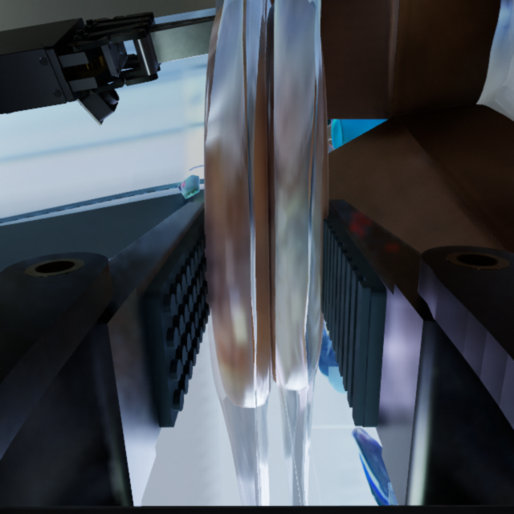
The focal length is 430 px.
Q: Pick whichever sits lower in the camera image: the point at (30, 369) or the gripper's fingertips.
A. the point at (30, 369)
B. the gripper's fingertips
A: A
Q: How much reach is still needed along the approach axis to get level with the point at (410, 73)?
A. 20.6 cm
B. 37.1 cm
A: A
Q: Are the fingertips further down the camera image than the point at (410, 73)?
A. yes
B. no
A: A
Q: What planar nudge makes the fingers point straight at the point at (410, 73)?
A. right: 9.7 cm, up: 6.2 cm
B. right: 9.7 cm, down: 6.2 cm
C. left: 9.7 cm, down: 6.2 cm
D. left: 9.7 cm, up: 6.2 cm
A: A
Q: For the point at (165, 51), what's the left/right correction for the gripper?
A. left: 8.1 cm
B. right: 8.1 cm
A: A
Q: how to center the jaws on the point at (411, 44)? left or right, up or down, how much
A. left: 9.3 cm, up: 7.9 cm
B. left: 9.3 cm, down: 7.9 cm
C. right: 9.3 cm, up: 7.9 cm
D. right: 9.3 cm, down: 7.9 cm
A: C
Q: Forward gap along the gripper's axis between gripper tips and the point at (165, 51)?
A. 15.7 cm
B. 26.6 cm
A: B
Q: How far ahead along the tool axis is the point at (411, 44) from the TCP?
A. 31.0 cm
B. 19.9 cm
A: B
